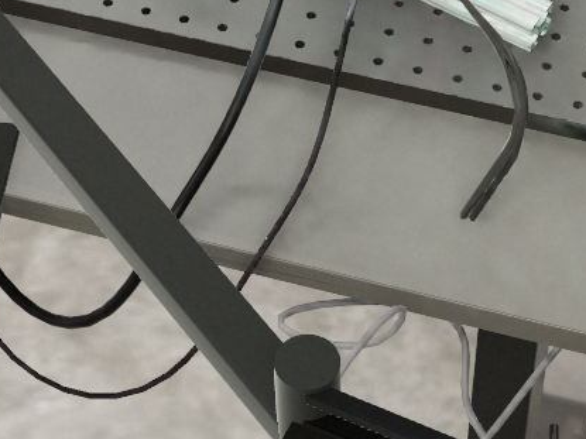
the surface at (542, 319) camera range (m): 1.31
distance from camera to the surface at (538, 65) (m): 1.41
far object the surface at (188, 345) vs the surface at (115, 58): surface at (188, 345)
shallower of the surface at (487, 117) and the surface at (122, 201): surface at (122, 201)
the surface at (61, 219) distance from viewpoint (m): 1.37
true distance the surface at (61, 219) to the surface at (188, 345) (m): 1.11
